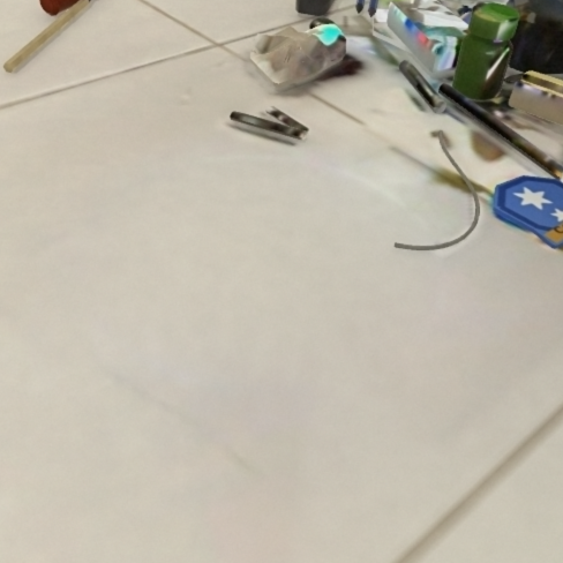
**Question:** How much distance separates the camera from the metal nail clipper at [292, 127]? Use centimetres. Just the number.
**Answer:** 53.7

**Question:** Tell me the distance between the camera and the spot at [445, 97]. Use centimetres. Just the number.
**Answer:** 58.9

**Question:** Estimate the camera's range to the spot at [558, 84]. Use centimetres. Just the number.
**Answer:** 57.6

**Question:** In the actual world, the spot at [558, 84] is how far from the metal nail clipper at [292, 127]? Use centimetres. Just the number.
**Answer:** 22.4

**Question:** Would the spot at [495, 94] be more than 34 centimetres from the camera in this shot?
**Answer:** Yep

